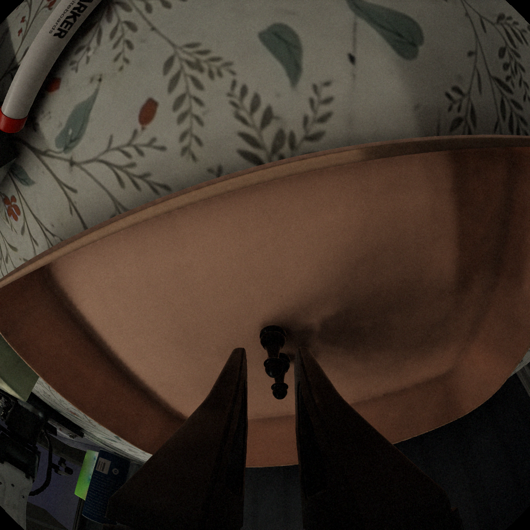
(1) how far is the spot at [457, 344] away from the gripper tips
[mm]
Solution: around 133 mm
(2) how much to nudge the hand left or right for the spot at [181, 108]
[mm]
Solution: left 29 mm
(3) sideways and vertical correction to aim the gripper at the spot at [114, 376], in mm?
Solution: left 102 mm and down 47 mm
(4) What is the depth gap between the gripper fingertips and the spot at [114, 376], along the approach direction only, in mm?
Solution: around 10 mm
(5) How far in front of the end effector tip, along its axis, is the spot at [181, 108], in mm?
Solution: around 18 mm
(6) How much do I need to move up or down, in my own frame, to center the gripper on the spot at [181, 108], in mm?
Solution: up 93 mm
